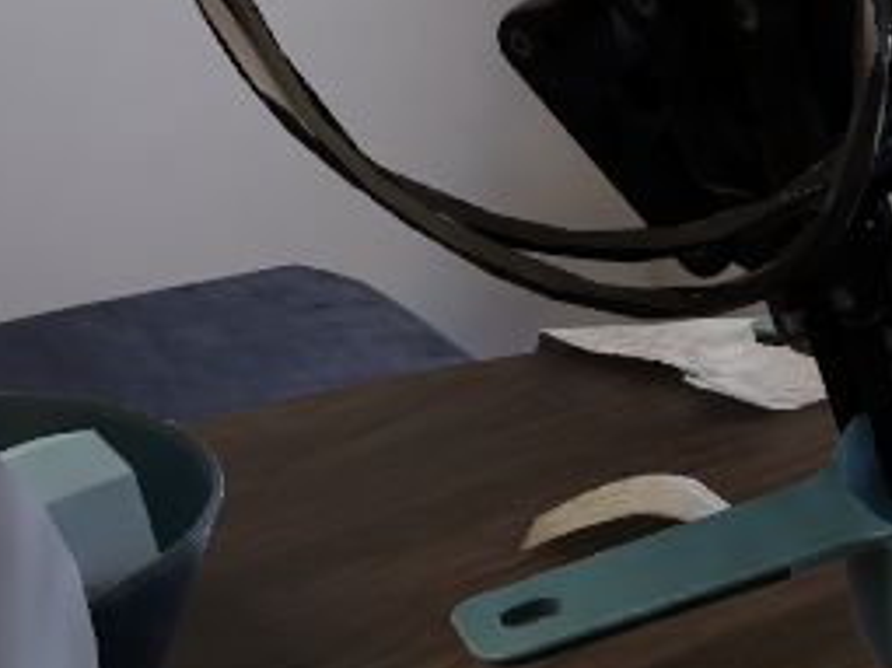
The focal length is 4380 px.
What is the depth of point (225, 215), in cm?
260.1
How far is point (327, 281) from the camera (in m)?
2.38
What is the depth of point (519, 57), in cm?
77.2
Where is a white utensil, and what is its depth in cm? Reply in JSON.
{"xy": [617, 498], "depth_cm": 122.7}
